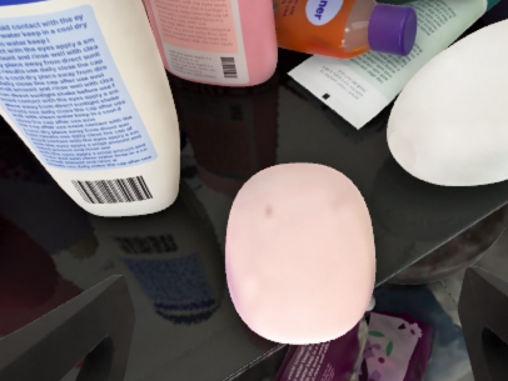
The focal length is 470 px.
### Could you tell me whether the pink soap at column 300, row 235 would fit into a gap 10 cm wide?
Yes

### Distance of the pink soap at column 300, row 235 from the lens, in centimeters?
It's 19.4 cm away.

